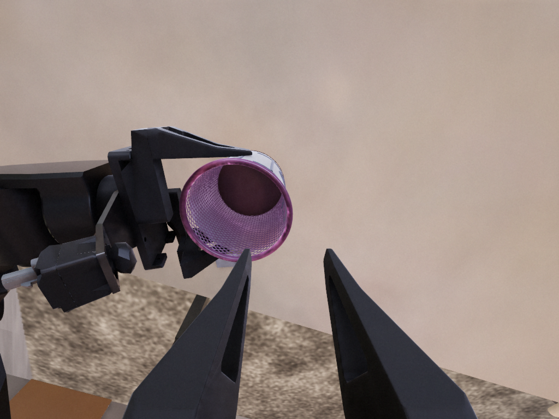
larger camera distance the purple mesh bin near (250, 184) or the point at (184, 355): purple mesh bin near (250, 184)
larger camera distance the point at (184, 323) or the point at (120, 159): point at (184, 323)
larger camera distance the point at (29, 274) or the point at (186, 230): point at (186, 230)
